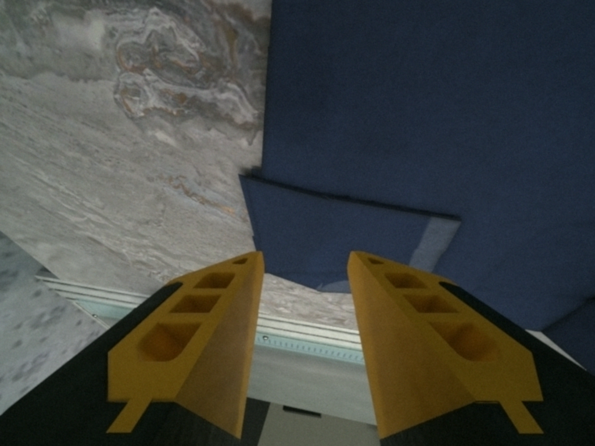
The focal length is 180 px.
Pixel (296, 252) is at a depth of 18.3 cm.
The distance from the camera to pixel (418, 77) is 9.7 cm.
The photo places pixel (212, 360) at a depth of 4.2 cm.
